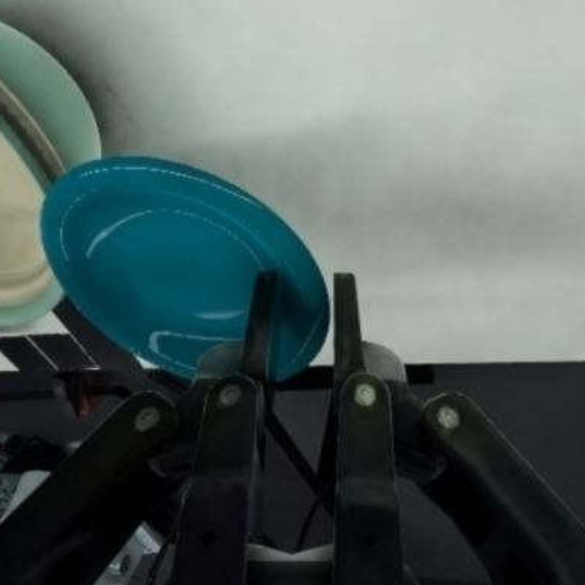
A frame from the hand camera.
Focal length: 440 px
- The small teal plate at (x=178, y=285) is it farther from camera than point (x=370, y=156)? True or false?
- False
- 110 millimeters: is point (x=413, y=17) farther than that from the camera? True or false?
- True
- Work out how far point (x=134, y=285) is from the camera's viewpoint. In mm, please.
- 169 millimeters
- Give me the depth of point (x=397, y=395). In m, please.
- 0.114 meters
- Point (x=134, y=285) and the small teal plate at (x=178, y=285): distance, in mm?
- 18 millimeters
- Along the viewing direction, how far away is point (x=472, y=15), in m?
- 0.156 meters
